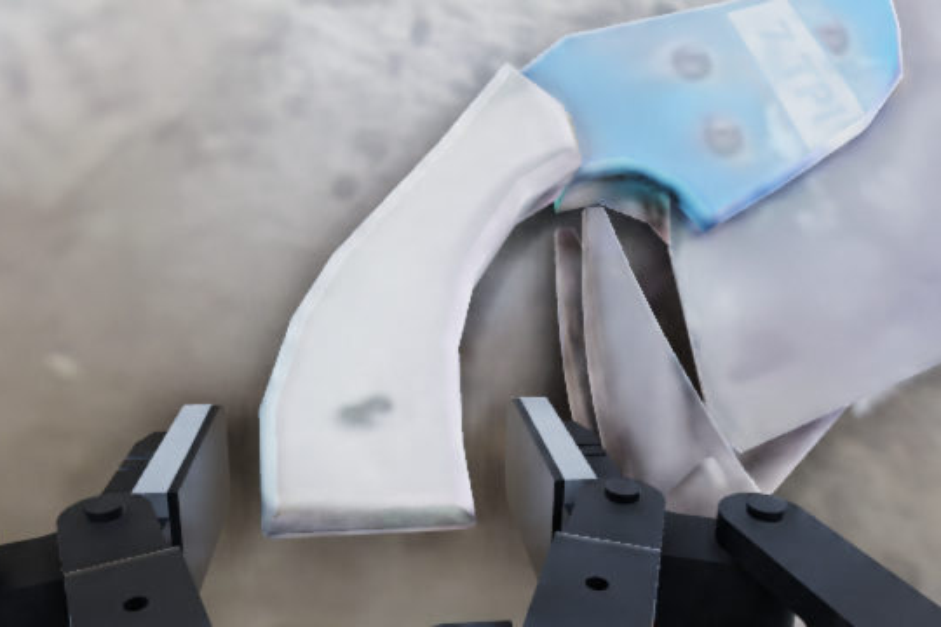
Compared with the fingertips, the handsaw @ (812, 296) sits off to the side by 0.09 m to the right.
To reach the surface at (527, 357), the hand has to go right.
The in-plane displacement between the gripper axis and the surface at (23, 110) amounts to 0.07 m to the left and 0.06 m up.
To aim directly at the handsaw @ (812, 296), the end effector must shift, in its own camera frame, up.
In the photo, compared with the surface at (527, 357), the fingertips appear lower.
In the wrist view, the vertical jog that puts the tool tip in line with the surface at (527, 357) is 0.01 m up.
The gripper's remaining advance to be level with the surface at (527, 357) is 0.02 m.
